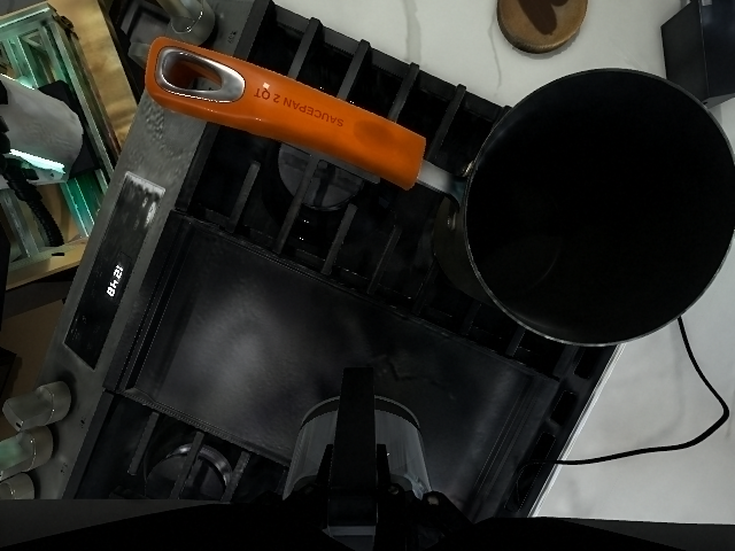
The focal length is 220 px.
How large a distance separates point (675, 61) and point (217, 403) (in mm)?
680

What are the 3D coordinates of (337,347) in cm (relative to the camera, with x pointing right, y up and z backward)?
(-3.6, -8.5, -26.1)

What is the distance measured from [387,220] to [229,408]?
314mm

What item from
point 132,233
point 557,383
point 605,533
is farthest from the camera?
point 132,233

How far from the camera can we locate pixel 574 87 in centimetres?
13.8

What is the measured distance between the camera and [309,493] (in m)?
0.109

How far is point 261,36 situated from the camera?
0.248 m

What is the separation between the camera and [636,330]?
0.143m

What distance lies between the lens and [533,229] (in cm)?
24.4

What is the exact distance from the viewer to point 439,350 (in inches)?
10.21

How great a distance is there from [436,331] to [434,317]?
21 mm

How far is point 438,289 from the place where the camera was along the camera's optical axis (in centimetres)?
31.9

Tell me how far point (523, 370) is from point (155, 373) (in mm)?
443

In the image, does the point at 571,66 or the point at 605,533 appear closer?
the point at 605,533

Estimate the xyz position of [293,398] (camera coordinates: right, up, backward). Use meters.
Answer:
(-0.089, -0.149, -0.264)

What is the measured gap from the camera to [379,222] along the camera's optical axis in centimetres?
31.5

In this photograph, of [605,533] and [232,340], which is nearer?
[605,533]
